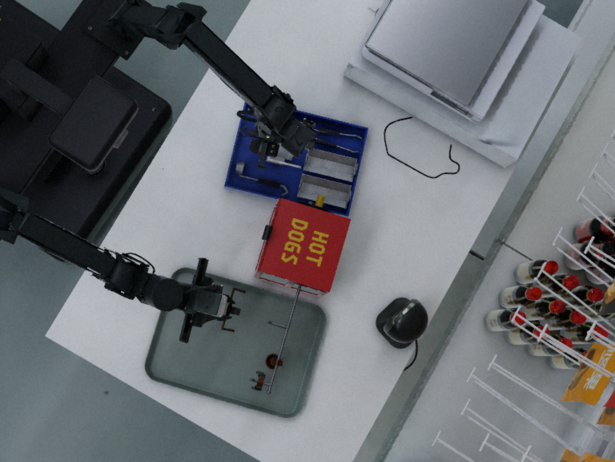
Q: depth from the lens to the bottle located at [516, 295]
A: The bottle located at [516, 295] sits about 8 feet away.
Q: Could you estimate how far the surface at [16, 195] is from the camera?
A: 6 feet.
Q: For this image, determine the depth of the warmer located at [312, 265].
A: 7 feet or so.
